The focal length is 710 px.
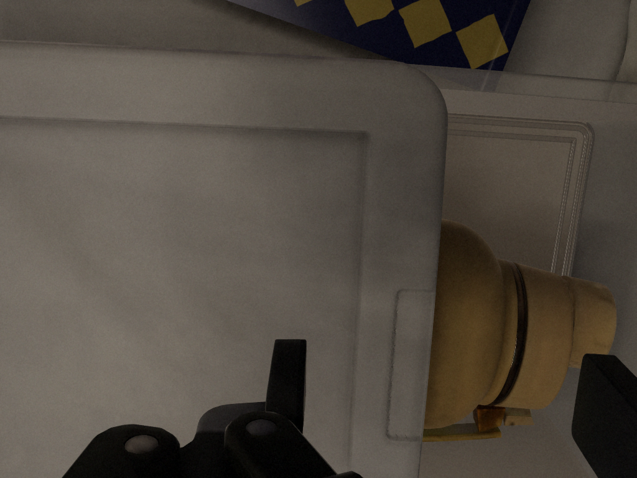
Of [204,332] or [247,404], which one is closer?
[247,404]

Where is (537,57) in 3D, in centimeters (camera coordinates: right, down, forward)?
(10.5, -8.7, 34.2)

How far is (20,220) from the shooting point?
23.8 cm

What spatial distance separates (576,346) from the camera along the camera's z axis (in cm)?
31.3

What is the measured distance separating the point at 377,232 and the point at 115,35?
18.2 centimetres

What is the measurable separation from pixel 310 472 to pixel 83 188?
15.9cm

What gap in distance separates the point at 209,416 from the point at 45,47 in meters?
0.141

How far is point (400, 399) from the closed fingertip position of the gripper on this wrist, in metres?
0.083

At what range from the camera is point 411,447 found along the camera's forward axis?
9.93 inches

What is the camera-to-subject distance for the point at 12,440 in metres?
0.261

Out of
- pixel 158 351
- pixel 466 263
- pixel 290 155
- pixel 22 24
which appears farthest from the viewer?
pixel 22 24

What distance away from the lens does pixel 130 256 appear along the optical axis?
0.790 feet

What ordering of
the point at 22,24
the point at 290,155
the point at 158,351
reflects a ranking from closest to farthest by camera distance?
the point at 290,155 < the point at 158,351 < the point at 22,24

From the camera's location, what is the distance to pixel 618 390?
5.65 inches

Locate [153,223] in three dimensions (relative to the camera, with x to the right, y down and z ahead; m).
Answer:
(-0.055, -0.005, 0.237)

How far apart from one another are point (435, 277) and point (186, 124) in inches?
3.72

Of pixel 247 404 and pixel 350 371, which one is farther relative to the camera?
pixel 350 371

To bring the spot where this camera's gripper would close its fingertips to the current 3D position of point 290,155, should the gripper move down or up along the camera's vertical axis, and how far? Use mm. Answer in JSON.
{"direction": "up", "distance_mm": 58}

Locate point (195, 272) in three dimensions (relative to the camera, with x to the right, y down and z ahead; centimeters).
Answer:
(-4.2, 1.1, 24.2)

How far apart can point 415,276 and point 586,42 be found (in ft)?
0.584

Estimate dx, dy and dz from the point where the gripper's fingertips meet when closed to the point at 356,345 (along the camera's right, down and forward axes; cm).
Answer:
(-1.5, 0.5, 7.5)

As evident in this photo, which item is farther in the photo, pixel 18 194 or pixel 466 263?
pixel 466 263

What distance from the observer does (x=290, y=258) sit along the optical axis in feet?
0.785

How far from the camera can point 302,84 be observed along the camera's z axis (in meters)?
0.219

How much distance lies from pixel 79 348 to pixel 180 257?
0.164 feet

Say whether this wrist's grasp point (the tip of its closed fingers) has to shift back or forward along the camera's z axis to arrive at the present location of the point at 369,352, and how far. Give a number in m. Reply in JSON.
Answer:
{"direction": "forward", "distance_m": 0.073}

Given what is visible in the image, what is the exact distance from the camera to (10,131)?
0.755 ft
